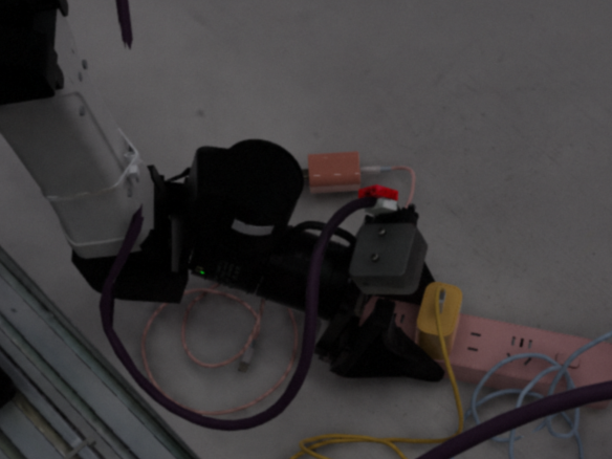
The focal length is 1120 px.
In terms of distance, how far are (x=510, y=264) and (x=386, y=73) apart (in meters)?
0.22

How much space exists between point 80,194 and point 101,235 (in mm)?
41

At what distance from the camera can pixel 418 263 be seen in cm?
72.6

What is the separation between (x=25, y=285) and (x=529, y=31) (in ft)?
1.65

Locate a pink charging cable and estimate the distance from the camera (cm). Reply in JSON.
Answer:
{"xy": [245, 356], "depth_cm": 87.3}

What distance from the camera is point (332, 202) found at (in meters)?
0.95

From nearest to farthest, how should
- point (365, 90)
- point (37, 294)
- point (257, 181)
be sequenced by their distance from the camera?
point (257, 181), point (37, 294), point (365, 90)

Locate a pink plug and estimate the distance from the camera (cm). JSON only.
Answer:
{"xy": [327, 180], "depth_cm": 91.9}

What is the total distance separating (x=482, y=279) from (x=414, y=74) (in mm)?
217

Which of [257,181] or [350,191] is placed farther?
[350,191]

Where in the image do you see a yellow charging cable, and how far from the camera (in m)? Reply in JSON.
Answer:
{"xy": [362, 437], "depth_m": 0.836}

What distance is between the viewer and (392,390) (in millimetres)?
858

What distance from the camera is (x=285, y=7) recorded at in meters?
1.07

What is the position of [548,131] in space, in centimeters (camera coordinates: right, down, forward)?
(21.1, -8.5, 97.6)

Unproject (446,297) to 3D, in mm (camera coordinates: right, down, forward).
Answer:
(103, 49, 819)

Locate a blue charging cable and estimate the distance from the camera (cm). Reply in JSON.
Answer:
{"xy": [516, 356], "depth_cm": 80.7}

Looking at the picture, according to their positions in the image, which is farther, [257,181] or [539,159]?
[539,159]

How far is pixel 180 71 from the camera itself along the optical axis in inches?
40.73

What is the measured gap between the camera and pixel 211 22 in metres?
1.06

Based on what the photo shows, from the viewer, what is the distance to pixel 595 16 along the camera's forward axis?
1.04 metres

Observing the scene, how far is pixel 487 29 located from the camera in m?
1.04
